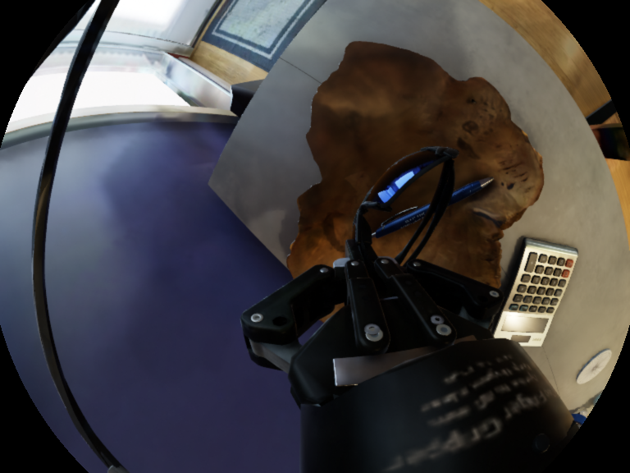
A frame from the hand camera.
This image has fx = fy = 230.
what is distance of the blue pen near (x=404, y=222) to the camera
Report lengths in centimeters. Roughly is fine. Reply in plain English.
It's 21 cm away.

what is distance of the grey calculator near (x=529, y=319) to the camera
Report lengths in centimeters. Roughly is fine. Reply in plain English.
It's 18 cm away.

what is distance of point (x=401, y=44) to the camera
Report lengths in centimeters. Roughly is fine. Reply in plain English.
It's 17 cm away.

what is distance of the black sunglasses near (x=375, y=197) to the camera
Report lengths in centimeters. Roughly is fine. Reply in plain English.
It's 14 cm away.

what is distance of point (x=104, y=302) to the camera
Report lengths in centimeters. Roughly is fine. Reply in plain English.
It's 15 cm away.

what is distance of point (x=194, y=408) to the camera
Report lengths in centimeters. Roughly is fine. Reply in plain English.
It's 15 cm away.

